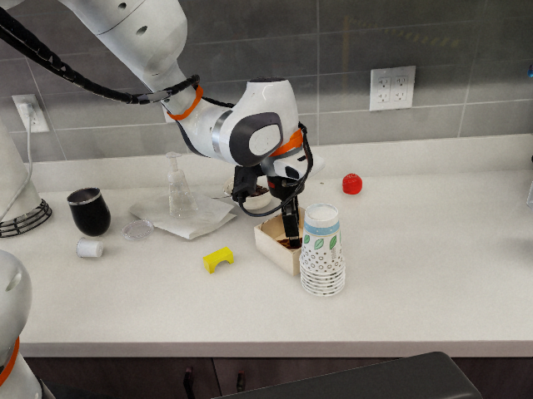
Please tell me how long the black tumbler is. In mm, please.
That's around 132 mm.
Before I do anything, I need to know how wide the clear pump bottle seen at (179,201) is. In mm, please.
Around 65 mm, I'd say.
